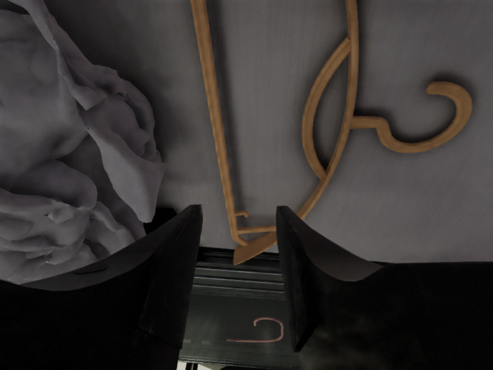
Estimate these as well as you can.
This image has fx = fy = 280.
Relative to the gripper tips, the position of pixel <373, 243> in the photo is lower.
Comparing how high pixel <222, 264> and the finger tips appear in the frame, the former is lower.
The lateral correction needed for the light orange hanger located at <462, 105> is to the right.
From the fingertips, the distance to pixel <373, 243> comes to 28.2 cm.
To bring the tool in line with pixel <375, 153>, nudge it right.
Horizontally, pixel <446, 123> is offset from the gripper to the right.
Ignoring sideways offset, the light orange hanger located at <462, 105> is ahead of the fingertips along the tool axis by 9.4 cm.
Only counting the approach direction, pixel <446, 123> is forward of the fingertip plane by 10.0 cm.
